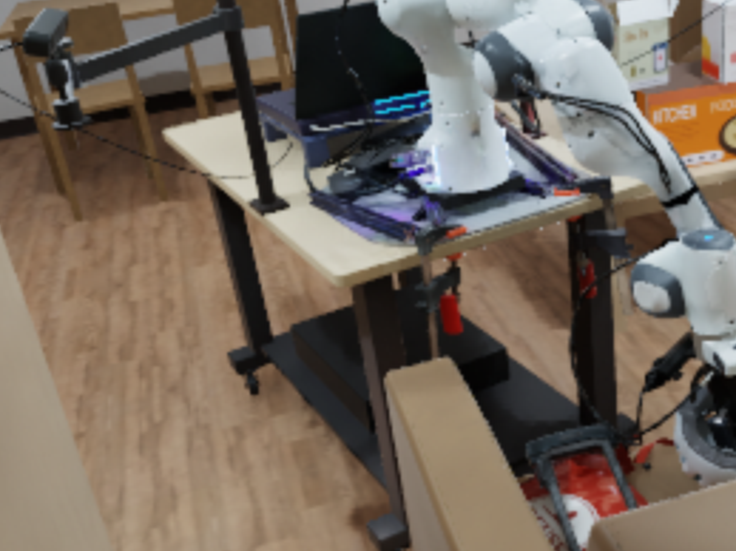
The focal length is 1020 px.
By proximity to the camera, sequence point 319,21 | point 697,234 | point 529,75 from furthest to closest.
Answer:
point 319,21 > point 529,75 > point 697,234

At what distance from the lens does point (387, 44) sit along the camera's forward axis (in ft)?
7.17

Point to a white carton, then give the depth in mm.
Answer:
[728,32], 2637 mm

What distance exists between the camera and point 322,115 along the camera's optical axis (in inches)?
88.70

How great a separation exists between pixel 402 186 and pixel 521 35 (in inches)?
23.27

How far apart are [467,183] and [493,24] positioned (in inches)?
14.38

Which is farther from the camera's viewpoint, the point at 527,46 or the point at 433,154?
the point at 433,154

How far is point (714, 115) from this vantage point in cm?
272.9

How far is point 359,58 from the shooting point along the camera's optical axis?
2.18 m

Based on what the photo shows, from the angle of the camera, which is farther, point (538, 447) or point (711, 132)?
point (711, 132)

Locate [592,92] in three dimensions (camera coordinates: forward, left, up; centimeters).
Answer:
(138.7, -30.7, 25.0)

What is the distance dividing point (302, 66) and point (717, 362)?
1.13 metres

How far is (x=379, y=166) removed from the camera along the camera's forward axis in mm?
2047

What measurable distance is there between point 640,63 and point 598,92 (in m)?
1.44

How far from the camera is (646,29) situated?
2.69 meters

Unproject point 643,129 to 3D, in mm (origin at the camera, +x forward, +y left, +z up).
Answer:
(1409, -386, 205)

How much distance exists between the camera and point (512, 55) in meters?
1.45

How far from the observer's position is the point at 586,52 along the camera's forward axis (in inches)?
54.89
